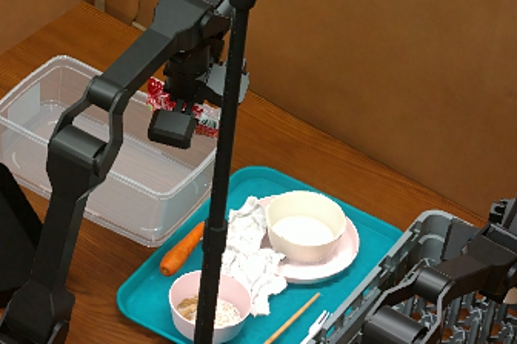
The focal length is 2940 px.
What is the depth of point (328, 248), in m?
4.307
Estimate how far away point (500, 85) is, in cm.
429.8
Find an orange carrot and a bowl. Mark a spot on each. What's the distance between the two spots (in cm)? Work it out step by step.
Orange carrot: pixel (186, 244), depth ≈ 429.6 cm
Bowl: pixel (319, 221), depth ≈ 438.6 cm
Gap across the image ≈ 20.0 cm
Depth gap = 438.6 − 429.6 = 9.0 cm
Total distance = √(gap across the image² + depth gap²) = √(20.0² + 9.0²) = 21.9 cm
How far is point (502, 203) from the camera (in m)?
3.980
